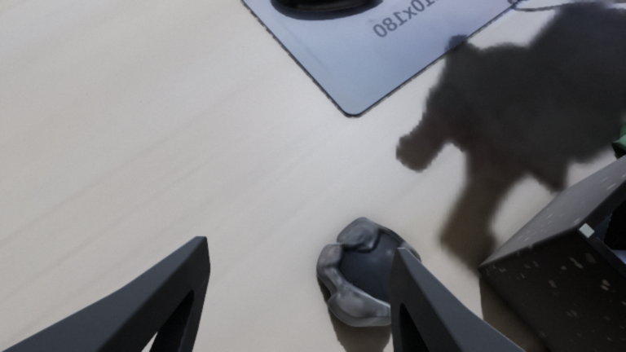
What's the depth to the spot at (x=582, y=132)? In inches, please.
11.7

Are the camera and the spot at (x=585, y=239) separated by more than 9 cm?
Yes

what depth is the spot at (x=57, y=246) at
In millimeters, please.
263

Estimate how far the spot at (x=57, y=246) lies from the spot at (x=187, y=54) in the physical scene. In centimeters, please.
17.6

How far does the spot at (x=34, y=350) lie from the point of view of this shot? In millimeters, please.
57

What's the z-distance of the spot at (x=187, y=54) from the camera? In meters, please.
0.325

